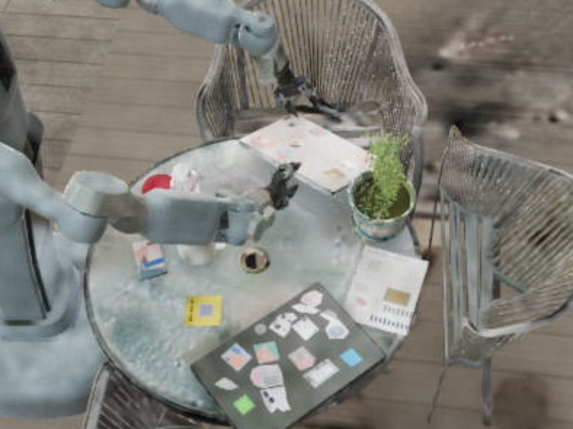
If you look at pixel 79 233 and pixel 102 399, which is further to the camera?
pixel 102 399

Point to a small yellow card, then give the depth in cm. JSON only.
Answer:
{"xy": [201, 316], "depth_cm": 188.3}

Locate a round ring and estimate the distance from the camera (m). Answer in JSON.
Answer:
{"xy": [266, 263], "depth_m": 1.961}

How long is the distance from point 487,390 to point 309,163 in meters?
0.81

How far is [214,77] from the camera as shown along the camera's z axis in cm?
234.6

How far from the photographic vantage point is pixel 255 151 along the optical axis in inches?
82.40

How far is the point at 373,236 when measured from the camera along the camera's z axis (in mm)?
1969

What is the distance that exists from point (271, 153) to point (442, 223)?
0.57m

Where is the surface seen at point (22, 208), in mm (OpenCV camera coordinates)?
(-588, -13, 1859)

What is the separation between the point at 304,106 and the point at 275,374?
1100 mm

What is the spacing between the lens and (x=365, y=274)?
1.94 m

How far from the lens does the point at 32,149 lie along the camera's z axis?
197.2 cm

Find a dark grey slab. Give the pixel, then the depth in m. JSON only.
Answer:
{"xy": [259, 373], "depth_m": 1.766}

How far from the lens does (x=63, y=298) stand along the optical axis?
2.35 m

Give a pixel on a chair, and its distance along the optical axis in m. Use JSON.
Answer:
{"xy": [474, 303], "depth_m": 2.185}

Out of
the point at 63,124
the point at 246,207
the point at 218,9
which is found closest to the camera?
the point at 246,207

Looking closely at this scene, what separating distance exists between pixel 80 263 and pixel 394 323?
1.09m

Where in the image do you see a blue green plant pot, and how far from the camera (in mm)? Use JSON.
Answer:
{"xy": [381, 202], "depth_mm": 1944}

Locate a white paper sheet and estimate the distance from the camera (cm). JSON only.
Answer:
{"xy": [370, 300], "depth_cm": 189.5}

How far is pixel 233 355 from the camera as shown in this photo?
1793mm

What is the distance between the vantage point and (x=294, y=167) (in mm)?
1912

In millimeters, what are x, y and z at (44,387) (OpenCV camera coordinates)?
(-671, 480, 2303)

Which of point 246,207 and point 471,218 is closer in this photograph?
point 246,207
